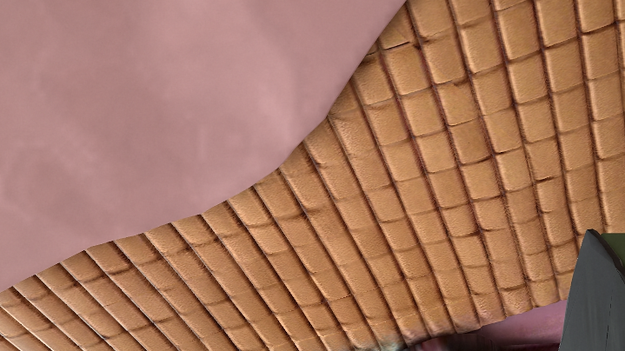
[request] How far is point (552,155) from me, looking through this camera?
[reply] 20.0 in
[request] Range to point (463,322)?
[reply] 25.1 in
[request] Depth estimate for point (274,205), please.
[reply] 20.7 in
[request] What's the depth to point (395,128)?
[reply] 18.9 in
[request] Between point (295,228) and point (542,45), which is further from where the shot was taken?
[reply] Point (295,228)
[request] Report the depth value at point (249,181).
[reply] 19.0 in
